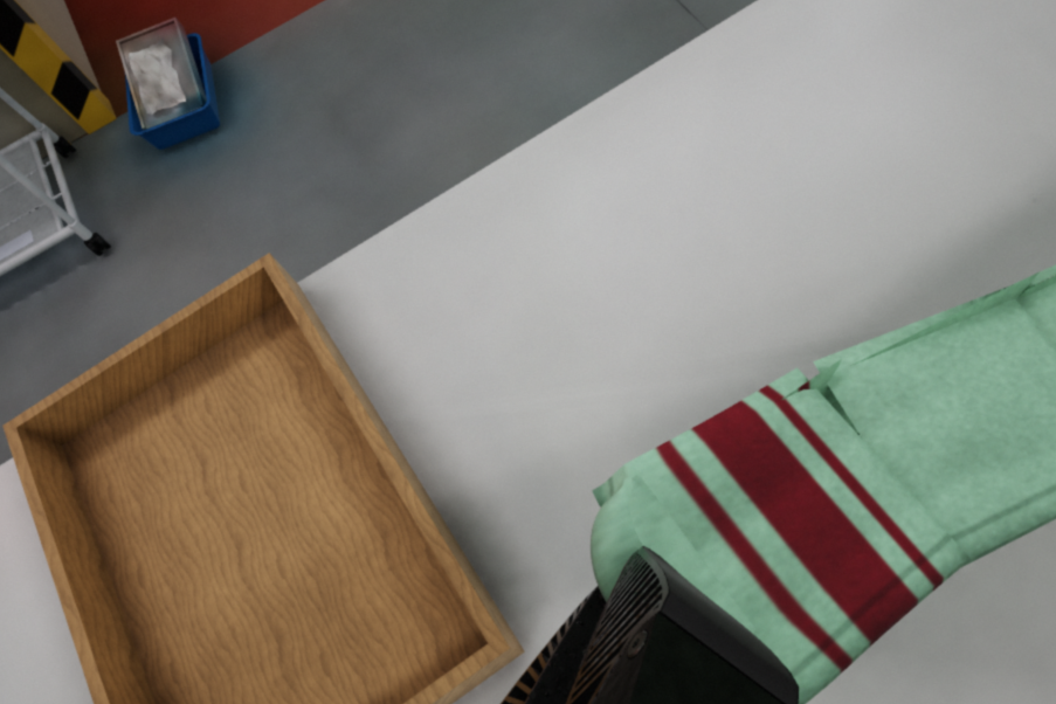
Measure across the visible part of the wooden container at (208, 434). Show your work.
Real size: about 20.5 cm
Opposite edges: (82, 668), (410, 466)
Size in the image = sqrt((410 - 82)^2 + (668 - 466)^2) = 385 px
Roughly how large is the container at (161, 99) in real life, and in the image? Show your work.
Real size: about 30.6 cm
Opposite edges: (158, 23), (177, 143)
Size in the image = sqrt((177 - 158)^2 + (143 - 23)^2) = 121 px
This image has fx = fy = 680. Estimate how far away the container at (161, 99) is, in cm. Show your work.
Distance from the camera = focal length * real size / size in the image = 680 * 30.6 / 121 = 172.0 cm
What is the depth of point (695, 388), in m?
0.40
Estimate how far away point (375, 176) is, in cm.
157.4
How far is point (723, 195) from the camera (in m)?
0.45
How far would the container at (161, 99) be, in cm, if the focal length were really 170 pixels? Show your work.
Distance from the camera = focal length * real size / size in the image = 170 * 30.6 / 121 = 43.0 cm
